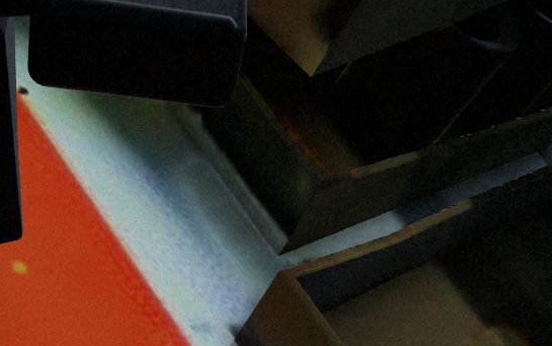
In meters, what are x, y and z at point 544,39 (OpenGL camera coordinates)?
(0.193, 0.096, -0.883)

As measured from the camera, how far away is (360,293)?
76.0 centimetres

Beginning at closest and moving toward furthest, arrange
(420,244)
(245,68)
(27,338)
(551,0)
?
(27,338), (420,244), (245,68), (551,0)

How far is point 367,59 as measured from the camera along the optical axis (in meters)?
0.85

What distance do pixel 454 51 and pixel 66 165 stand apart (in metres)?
0.26

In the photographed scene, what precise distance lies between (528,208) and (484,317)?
127mm

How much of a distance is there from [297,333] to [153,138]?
0.19 meters

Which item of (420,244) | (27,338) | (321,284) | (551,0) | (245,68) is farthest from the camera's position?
(551,0)

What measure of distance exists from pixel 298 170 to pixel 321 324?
0.452ft

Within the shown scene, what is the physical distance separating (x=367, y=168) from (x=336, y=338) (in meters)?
0.17

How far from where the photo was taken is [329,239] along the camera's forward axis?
31.13 inches

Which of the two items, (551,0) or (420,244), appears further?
(551,0)

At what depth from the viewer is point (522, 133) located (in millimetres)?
914

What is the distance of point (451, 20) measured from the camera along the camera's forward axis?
2.448 feet

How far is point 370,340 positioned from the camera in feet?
2.43

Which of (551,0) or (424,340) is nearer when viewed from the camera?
(424,340)

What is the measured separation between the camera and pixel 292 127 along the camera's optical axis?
0.84 metres

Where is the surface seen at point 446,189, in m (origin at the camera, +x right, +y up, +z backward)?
(0.124, -0.012, -0.893)

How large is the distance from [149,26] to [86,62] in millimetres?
15

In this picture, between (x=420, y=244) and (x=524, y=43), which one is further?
(x=524, y=43)

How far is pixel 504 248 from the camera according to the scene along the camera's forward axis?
2.866 ft

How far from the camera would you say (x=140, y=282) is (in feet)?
2.25

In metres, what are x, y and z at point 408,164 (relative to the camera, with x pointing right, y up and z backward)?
(0.086, 0.005, -0.799)
